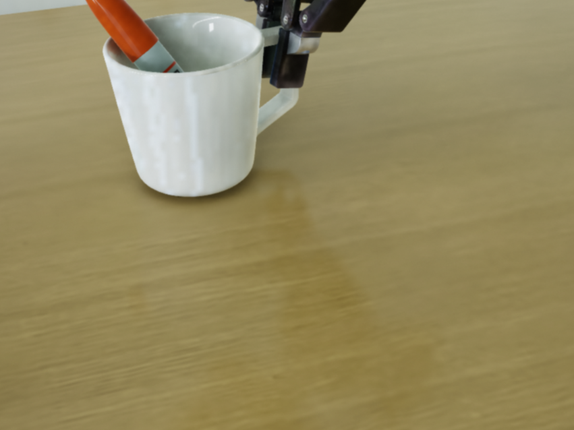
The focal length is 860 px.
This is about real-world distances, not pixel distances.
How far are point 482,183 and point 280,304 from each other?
17.0 centimetres

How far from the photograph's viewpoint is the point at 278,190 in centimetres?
53.7

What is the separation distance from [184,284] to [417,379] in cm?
13.6

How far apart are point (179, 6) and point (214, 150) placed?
0.35 metres

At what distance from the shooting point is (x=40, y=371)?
0.41 meters

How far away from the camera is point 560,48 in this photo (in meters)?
0.71

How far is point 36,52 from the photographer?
0.73 m

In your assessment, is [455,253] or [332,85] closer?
[455,253]

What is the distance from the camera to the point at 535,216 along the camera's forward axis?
1.660ft

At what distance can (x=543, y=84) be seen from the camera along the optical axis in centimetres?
65.3

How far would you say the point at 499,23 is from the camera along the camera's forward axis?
0.76 metres

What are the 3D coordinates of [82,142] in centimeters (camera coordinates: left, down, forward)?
(14.2, -5.0, 59.5)

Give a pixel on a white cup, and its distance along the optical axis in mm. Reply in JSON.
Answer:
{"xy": [168, 133], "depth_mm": 494}

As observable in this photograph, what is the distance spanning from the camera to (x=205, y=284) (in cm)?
45.9

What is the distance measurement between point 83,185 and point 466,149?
0.827ft

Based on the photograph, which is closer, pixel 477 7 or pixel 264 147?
pixel 264 147

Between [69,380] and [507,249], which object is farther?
[507,249]

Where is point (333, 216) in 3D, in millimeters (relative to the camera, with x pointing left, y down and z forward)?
(-28, 1, 511)
